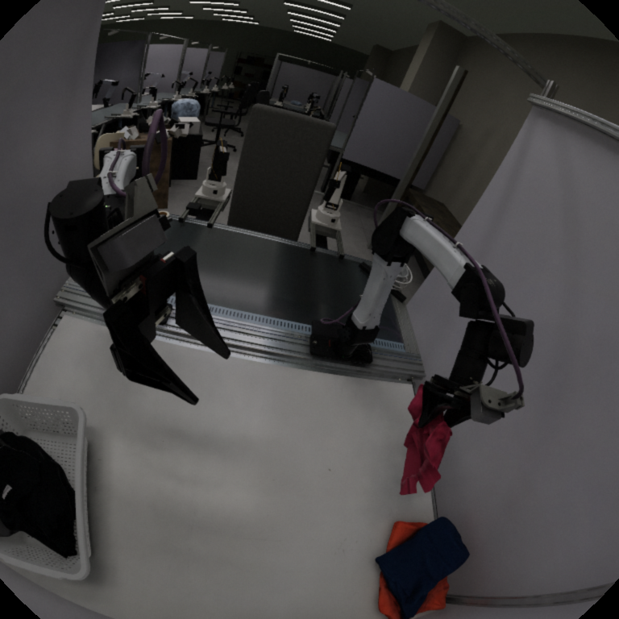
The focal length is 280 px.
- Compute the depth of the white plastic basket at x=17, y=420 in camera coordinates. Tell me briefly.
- 35.4cm.
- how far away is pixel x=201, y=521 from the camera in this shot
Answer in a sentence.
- I'd say 43.3cm.
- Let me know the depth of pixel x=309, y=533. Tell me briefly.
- Close to 47.6cm.
